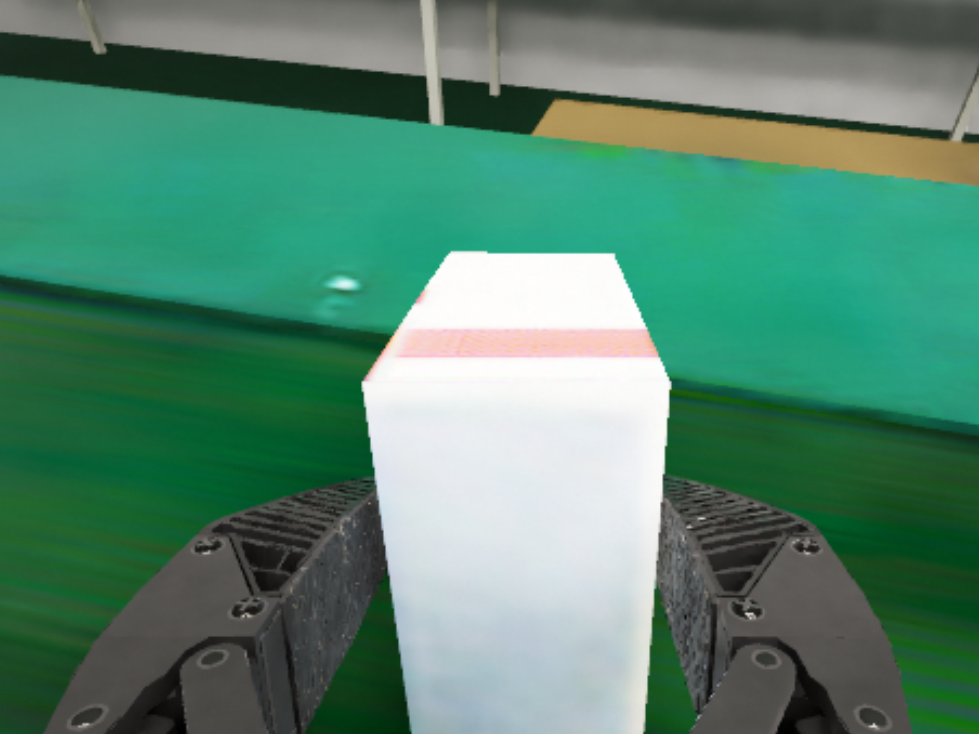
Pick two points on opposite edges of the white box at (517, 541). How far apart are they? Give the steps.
Actual span ~ 6.0 cm
Edge pixels: (383, 541), (657, 541)
Apparent span = 657 - 383 = 274 px
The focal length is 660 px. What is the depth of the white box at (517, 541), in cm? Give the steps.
Depth = focal length * actual span / apparent span = 660 * 6.0 / 274 = 14.5 cm
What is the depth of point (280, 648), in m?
0.105
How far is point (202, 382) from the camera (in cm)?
38.3
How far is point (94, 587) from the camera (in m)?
0.279
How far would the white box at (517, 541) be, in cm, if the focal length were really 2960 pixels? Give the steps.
Depth = focal length * actual span / apparent span = 2960 * 6.0 / 274 = 64.8 cm
